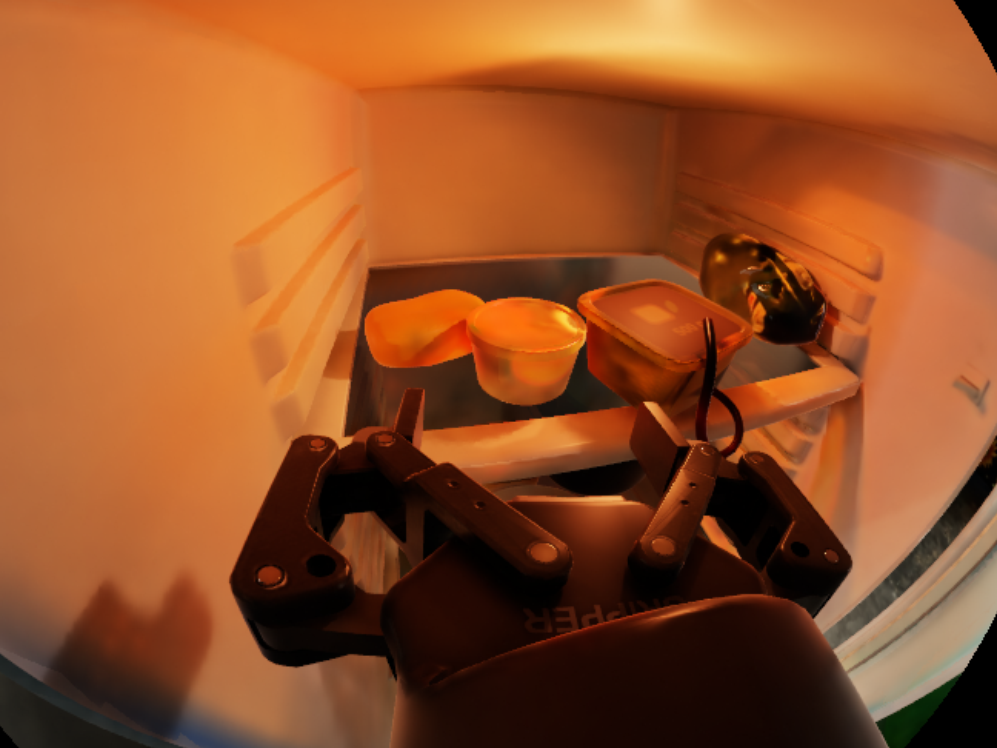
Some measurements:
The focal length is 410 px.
wrist cam: the food tub near (679, 339) above or below the jaws' center line, how far
Measure in meters. Digits only. Positive means up.
0.006
wrist cam: the spot at pixel (479, 53) above or below the jaws' center line, how far
Measure in meters. Digits only. Positive means up.
0.197
wrist cam: the spot at pixel (279, 265) above or below the jaws' center line, how far
Measure in meters. Digits only. Positive means up.
0.053
